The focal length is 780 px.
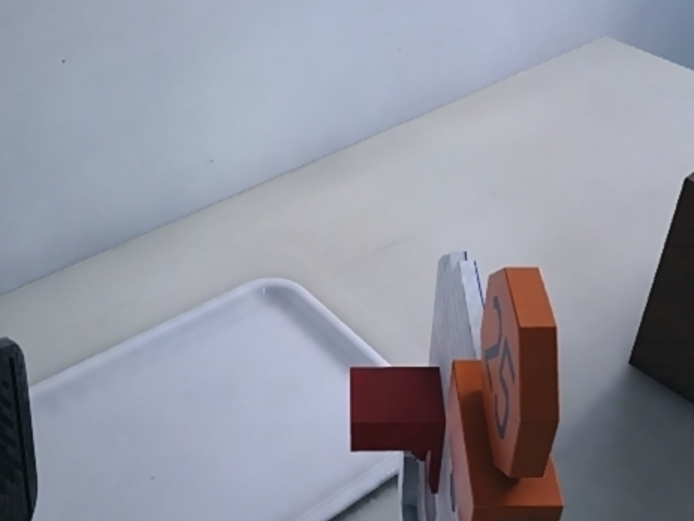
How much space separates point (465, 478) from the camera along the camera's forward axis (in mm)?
164

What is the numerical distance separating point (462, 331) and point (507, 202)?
48.6 cm

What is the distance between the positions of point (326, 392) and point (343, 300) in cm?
9.4

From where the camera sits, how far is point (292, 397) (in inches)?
20.11

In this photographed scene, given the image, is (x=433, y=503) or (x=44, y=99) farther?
(x=44, y=99)

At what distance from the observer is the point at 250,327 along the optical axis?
563 millimetres

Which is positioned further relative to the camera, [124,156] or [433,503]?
[124,156]

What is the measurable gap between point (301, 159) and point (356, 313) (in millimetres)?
207

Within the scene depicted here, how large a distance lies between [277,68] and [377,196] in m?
0.139

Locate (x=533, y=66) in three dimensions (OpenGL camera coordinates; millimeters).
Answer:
(209, 218, -882)

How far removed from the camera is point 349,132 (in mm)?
750

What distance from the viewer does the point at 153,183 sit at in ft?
2.090

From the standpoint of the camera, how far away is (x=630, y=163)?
28.52 inches

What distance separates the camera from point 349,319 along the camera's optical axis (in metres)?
0.571

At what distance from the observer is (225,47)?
0.616 m

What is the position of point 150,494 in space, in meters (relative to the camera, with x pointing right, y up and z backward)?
(-0.114, -0.136, -0.456)

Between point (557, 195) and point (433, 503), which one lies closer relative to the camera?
point (433, 503)
